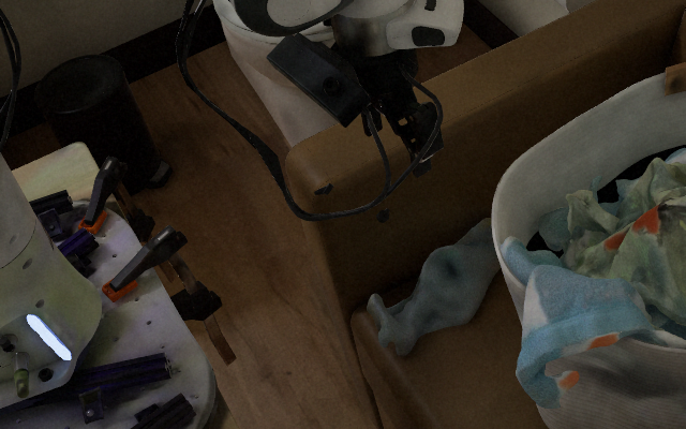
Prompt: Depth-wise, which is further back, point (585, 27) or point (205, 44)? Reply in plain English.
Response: My answer is point (205, 44).

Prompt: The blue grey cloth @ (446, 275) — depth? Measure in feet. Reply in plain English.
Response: 4.5 ft, roughly.

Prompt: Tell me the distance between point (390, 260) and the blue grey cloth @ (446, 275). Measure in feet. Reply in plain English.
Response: 0.3 ft

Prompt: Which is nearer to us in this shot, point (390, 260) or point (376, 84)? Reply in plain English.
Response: Point (376, 84) is the nearer one.

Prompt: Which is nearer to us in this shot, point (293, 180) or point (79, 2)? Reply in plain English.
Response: Point (293, 180) sits closer.

